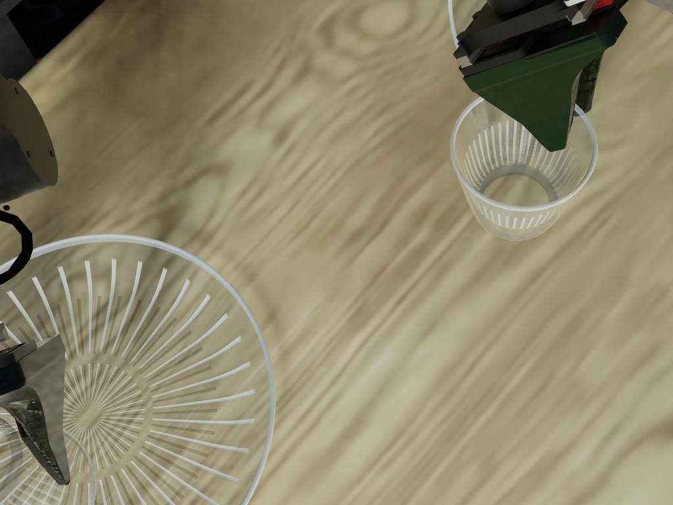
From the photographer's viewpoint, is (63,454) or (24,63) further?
(24,63)

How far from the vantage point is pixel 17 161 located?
0.46 meters

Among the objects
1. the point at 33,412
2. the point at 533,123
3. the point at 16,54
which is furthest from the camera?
the point at 16,54

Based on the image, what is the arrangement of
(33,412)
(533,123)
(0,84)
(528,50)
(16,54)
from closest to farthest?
(0,84)
(33,412)
(528,50)
(533,123)
(16,54)

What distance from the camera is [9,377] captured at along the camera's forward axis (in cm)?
44.6

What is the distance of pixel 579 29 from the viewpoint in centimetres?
50.6

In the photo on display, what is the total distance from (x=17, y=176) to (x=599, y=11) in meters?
0.31

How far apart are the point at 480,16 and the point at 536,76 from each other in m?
0.05

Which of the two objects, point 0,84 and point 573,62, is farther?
point 573,62

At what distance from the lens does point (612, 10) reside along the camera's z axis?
49.7 cm

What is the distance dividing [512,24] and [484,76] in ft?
0.14

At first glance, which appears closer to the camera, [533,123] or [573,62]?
[573,62]

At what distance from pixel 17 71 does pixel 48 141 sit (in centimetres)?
37.6

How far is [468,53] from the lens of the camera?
549 millimetres

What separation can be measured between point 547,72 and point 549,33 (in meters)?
0.02

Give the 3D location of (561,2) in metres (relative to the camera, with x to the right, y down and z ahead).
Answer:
(0.116, -0.128, 0.496)

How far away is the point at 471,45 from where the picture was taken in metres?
0.55

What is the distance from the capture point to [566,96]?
0.55 m

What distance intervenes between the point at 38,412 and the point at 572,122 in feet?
1.14

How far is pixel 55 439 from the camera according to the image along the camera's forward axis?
527 mm

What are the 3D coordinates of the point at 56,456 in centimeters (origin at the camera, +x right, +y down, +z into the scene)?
(-15.2, 11.1, 52.3)

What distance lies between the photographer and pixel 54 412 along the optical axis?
0.52 metres

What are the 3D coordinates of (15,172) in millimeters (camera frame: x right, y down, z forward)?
(-154, -38, 461)
